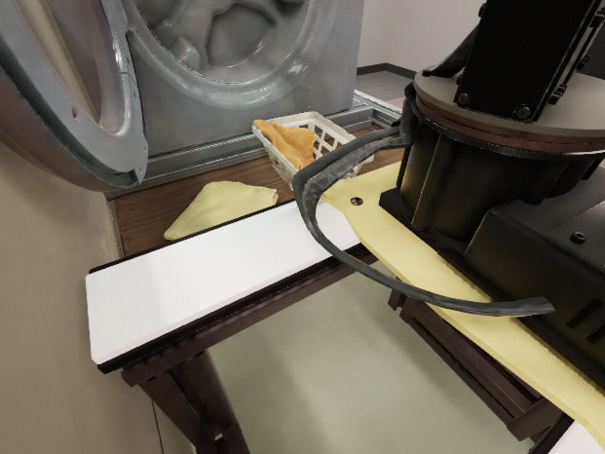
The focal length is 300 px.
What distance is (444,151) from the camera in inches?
5.50

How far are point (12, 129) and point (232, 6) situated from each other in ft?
1.417

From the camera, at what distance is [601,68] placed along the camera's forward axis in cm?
135.4

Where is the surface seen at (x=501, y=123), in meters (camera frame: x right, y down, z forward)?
(0.077, -0.040, 0.114)

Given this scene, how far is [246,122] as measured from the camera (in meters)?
0.427

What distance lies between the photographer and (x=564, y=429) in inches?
4.47

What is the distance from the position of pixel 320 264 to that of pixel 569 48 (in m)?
0.136

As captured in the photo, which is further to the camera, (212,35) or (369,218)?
(212,35)

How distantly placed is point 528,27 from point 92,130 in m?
0.205

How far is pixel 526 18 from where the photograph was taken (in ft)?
0.314

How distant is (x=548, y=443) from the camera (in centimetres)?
11.0

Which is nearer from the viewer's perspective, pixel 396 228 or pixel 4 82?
pixel 4 82

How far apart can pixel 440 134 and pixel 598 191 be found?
0.081 m

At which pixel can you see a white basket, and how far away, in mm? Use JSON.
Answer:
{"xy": [334, 131], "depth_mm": 407}

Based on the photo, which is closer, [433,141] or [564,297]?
[564,297]

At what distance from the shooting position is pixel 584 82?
148 millimetres

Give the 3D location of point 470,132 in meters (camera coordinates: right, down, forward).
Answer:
(0.072, -0.041, 0.126)

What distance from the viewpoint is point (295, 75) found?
43.1 centimetres
